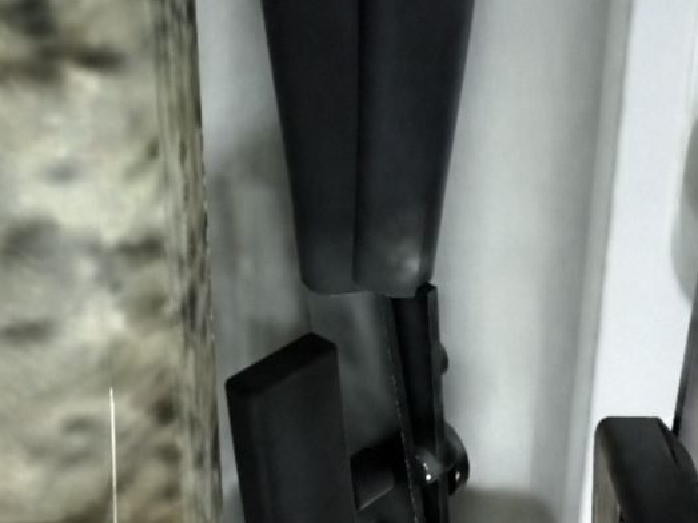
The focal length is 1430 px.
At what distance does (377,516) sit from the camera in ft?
0.969

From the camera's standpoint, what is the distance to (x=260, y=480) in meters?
0.259

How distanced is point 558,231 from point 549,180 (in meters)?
0.010

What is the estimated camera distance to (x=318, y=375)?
0.260m

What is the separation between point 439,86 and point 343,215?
0.102 ft

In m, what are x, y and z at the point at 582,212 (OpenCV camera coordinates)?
(0.043, -0.009, 0.261)

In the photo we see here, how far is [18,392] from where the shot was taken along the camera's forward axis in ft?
0.562

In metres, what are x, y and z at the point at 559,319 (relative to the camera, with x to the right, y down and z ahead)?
(0.041, 0.011, 0.277)

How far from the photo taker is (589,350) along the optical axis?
0.825ft

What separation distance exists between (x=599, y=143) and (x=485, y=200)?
3.1cm

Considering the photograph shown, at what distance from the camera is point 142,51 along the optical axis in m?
0.156

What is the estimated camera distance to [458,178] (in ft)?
0.878

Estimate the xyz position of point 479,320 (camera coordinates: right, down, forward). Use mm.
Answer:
(26, 12, 282)

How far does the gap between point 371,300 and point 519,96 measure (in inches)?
1.81

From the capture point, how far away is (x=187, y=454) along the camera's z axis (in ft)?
0.608

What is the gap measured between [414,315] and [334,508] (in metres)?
0.043

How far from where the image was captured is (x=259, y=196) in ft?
0.909
